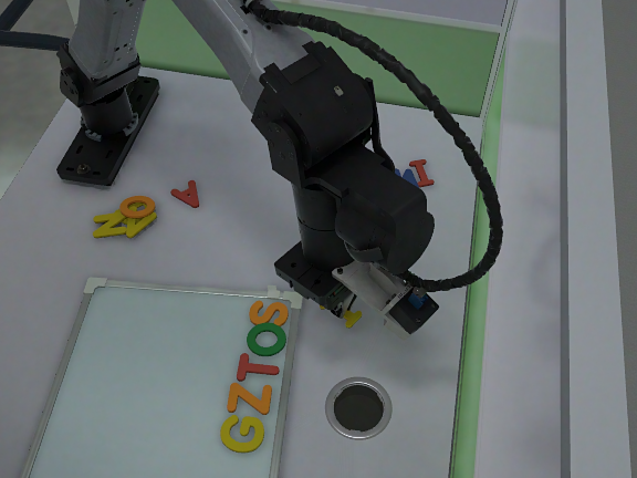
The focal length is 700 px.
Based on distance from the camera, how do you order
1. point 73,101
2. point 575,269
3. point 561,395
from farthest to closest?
point 73,101 > point 575,269 > point 561,395

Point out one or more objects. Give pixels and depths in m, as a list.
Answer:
- whiteboard (132,377): 0.743 m

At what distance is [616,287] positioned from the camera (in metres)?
0.338

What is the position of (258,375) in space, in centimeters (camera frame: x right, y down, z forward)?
(-6.3, 14.4, 74.3)

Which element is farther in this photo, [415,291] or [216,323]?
[216,323]

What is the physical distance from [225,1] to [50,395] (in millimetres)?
443

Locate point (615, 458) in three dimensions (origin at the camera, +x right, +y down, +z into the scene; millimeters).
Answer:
(123, 91, 286)

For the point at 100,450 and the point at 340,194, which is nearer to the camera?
the point at 340,194

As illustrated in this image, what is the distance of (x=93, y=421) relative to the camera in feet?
2.346

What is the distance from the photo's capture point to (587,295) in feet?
1.098

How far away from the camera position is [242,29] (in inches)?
20.66

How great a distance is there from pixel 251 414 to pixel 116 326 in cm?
18.5

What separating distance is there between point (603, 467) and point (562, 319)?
77 mm

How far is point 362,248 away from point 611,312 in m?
0.251

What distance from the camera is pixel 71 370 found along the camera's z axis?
0.750 metres

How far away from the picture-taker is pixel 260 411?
2.344ft

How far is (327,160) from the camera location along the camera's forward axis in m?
0.561

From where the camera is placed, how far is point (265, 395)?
0.725 meters
